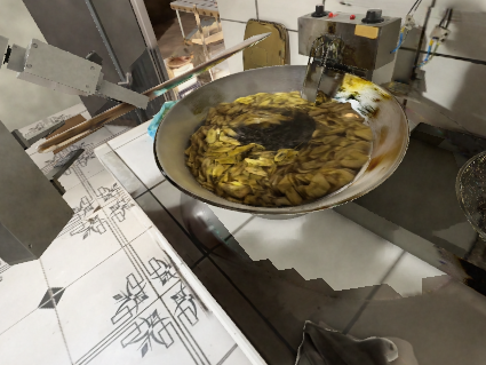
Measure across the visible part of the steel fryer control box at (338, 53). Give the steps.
Physical span ≈ 26.5 cm
Edge pixels: (298, 53), (395, 53)
Apparent span = 395 - 298 = 97 px
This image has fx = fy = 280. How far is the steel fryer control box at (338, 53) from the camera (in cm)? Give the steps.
Depth = focal length × physical span / apparent span = 280 × 26.5 / 97 = 76.5 cm
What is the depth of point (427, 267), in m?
0.573
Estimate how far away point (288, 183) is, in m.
0.574
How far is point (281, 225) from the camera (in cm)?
69.8
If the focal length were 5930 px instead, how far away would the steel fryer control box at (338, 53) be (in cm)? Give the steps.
Depth = focal length × physical span / apparent span = 5930 × 26.5 / 97 = 1620.1 cm
